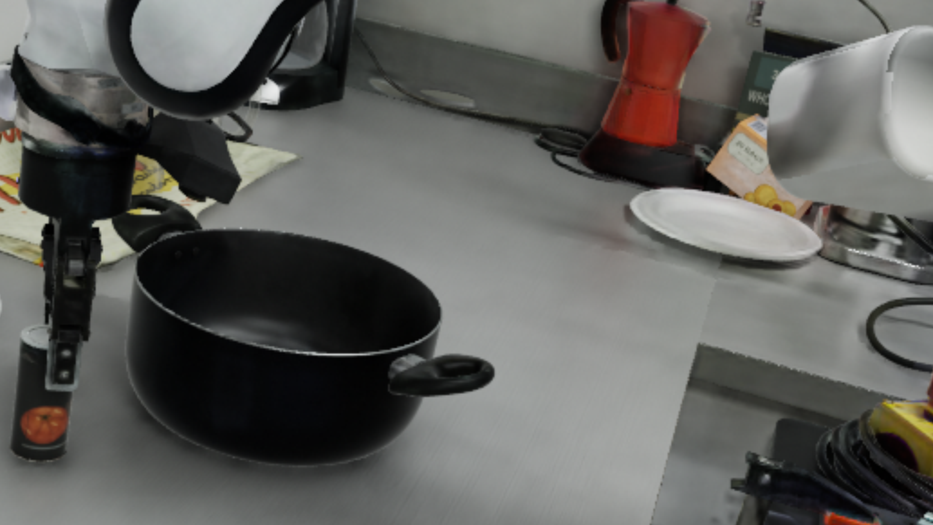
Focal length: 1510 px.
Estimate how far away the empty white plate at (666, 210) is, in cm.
179.7
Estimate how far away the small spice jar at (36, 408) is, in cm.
105.2
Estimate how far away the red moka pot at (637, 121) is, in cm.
197.5
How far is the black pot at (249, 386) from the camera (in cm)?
114.9
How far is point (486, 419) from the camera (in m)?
1.265
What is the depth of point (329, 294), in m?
1.301
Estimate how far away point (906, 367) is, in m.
1.538
